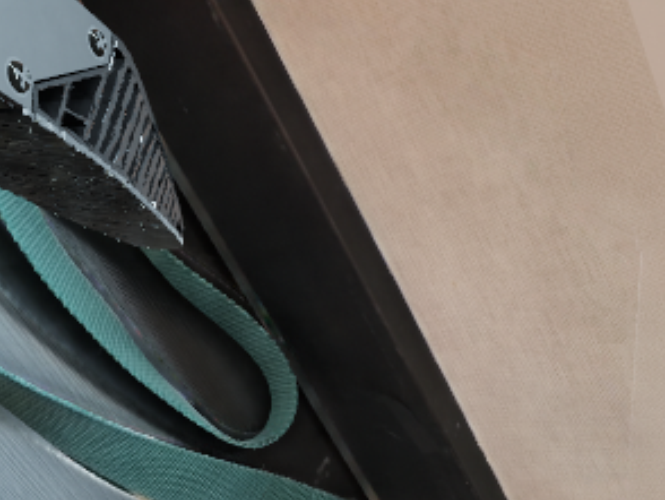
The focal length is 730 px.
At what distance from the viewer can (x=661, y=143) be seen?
25.2 centimetres

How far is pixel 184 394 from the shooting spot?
1.317 feet

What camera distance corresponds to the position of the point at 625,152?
26.2 centimetres

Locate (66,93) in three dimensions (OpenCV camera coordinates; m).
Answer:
(-0.043, -0.025, 0.138)

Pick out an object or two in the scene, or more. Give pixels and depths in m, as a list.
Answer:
- green webbing belt [256, 498]: 0.405 m

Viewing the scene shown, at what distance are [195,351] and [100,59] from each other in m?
0.279

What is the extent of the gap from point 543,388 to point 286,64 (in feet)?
0.631

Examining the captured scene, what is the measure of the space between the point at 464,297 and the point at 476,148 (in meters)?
0.077

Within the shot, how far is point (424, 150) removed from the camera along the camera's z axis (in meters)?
0.326

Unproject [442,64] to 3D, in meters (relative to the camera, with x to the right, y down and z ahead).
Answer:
(0.045, -0.072, 0.300)

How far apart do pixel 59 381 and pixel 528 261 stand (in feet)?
0.739

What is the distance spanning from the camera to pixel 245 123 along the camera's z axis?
0.363 metres

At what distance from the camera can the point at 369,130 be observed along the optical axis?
341mm

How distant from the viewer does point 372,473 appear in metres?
0.442

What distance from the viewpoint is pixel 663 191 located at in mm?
258
